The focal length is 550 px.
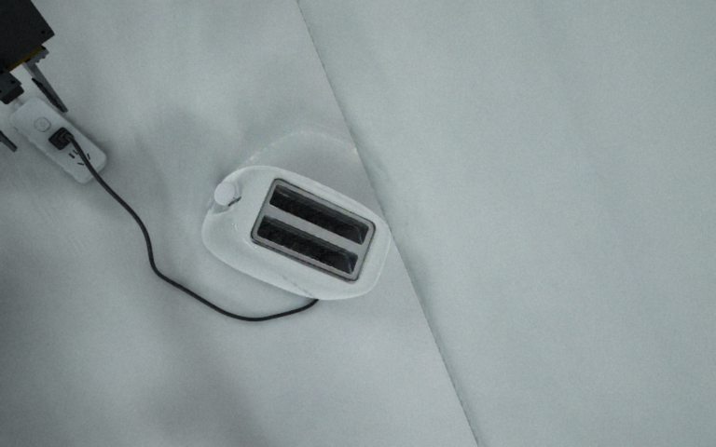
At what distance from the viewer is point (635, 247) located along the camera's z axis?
0.520m

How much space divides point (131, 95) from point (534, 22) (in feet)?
1.816

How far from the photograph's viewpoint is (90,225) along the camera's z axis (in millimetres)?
745

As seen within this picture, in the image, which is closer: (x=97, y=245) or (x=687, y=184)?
(x=687, y=184)

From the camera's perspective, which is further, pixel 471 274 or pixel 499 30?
pixel 471 274

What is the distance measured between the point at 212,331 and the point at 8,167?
343 millimetres

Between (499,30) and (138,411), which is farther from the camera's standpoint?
(138,411)

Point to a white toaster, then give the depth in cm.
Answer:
(285, 226), 71.0 cm

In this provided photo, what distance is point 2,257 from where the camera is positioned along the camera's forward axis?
701 millimetres

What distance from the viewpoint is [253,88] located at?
2.793 feet

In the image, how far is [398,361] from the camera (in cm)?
91.3

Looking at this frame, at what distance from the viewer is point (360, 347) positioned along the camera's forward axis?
0.887m

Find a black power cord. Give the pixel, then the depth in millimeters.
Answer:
(177,285), 768 millimeters

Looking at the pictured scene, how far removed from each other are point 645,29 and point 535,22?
110mm

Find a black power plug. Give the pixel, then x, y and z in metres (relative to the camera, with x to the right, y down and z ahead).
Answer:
(60,143), at (-0.376, -0.101, 0.693)

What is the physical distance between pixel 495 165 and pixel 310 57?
1.315 feet

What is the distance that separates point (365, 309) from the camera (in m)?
0.897

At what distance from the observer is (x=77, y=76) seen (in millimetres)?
753

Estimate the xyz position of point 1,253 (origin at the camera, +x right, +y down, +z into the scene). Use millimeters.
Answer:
(-455, 39, 701)

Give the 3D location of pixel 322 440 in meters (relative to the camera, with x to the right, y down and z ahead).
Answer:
(-0.056, 0.335, 0.849)
